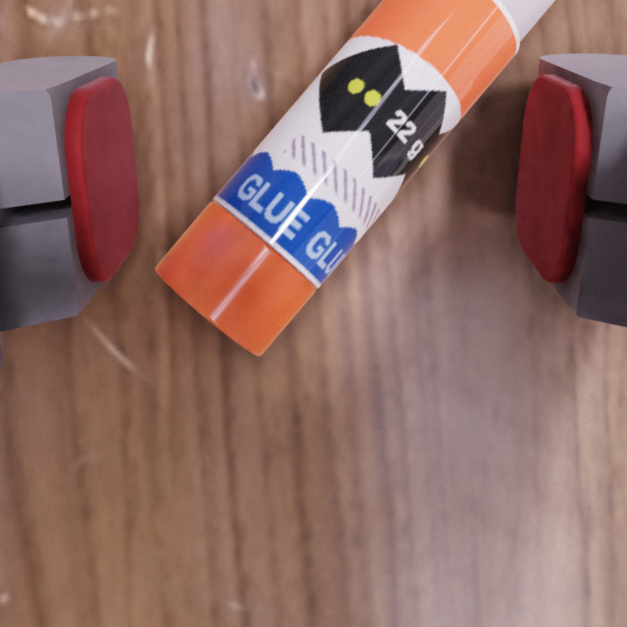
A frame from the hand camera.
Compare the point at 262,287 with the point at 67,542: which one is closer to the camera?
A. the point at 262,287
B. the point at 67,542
A. the point at 262,287
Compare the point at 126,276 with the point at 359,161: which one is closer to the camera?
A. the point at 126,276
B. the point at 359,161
B. the point at 359,161
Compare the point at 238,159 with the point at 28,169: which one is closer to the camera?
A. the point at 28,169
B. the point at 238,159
A. the point at 28,169
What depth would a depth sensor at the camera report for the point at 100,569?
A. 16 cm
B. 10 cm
A. 16 cm
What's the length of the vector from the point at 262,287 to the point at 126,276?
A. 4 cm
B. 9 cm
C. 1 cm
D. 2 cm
A. 4 cm
